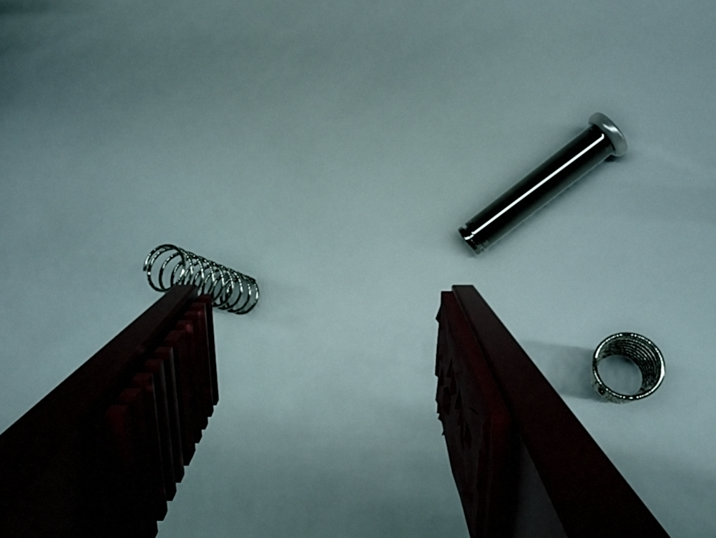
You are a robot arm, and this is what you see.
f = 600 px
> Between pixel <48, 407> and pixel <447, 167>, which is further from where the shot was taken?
That would be pixel <447, 167>.
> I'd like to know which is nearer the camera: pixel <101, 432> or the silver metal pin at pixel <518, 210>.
pixel <101, 432>
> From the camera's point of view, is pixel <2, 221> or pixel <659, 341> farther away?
The farther one is pixel <2, 221>.
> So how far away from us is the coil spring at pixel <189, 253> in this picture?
I'd estimate 20.5cm.
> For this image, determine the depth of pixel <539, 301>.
About 20.2cm.
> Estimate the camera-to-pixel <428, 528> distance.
It's roughly 19.9cm from the lens.
